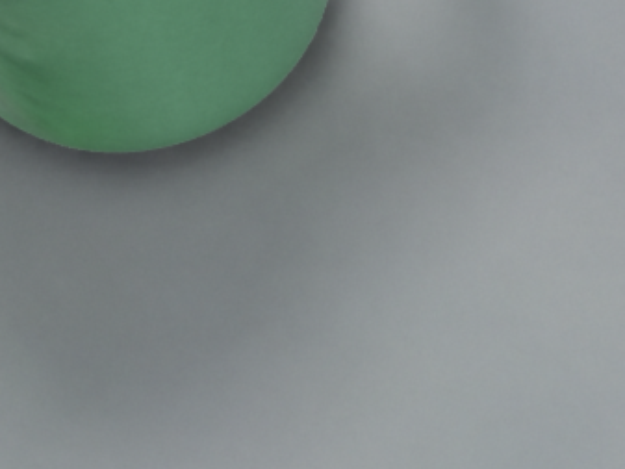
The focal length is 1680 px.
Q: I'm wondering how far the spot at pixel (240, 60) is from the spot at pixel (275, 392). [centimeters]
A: 6 centimetres
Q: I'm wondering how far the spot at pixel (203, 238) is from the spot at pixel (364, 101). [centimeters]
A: 4 centimetres
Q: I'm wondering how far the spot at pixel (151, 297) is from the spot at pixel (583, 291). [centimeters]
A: 8 centimetres
